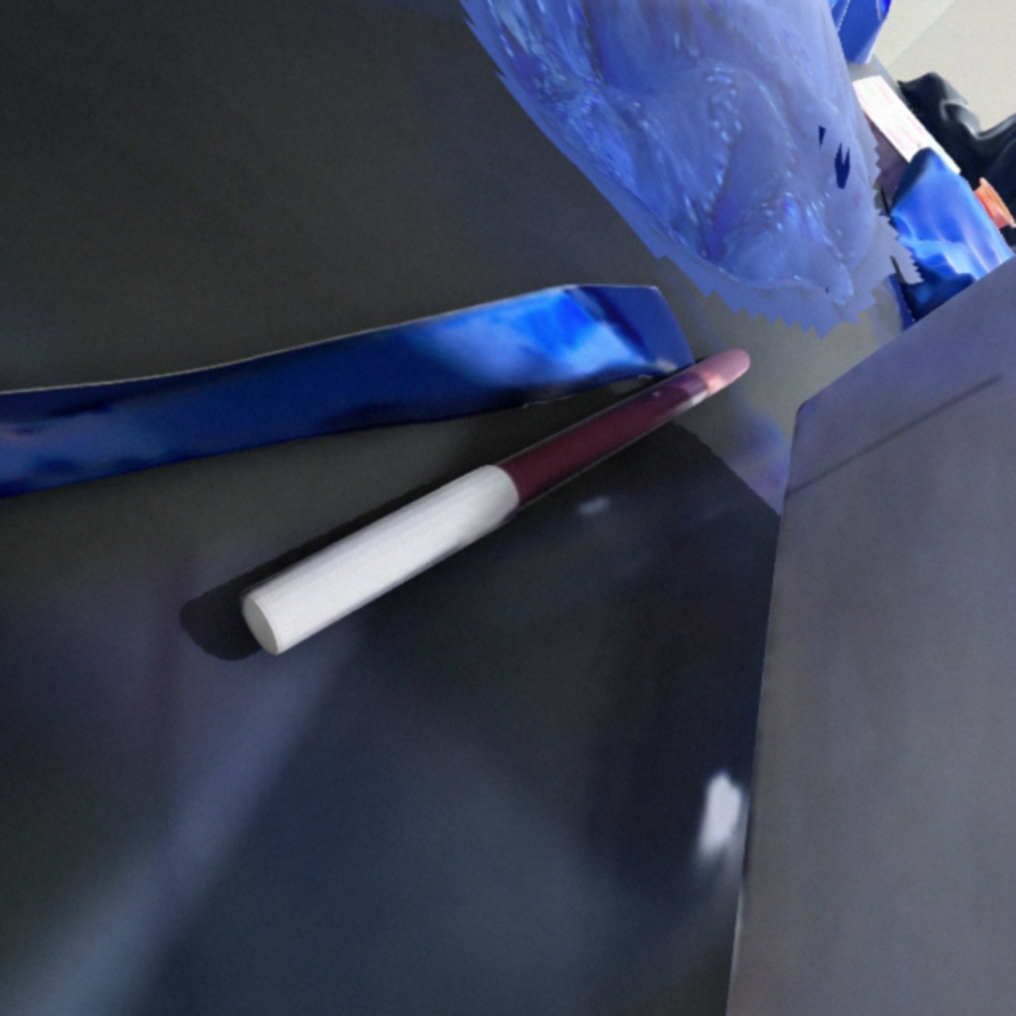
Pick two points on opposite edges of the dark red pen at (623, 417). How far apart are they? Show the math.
True size ≈ 1.0 cm
Opposite edges: (616, 403), (635, 441)
Size in the image = √((635 - 616)² + (441 - 403)²) = 42 px
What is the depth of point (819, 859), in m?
0.076
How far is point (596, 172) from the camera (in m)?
0.140
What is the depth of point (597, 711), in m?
0.111
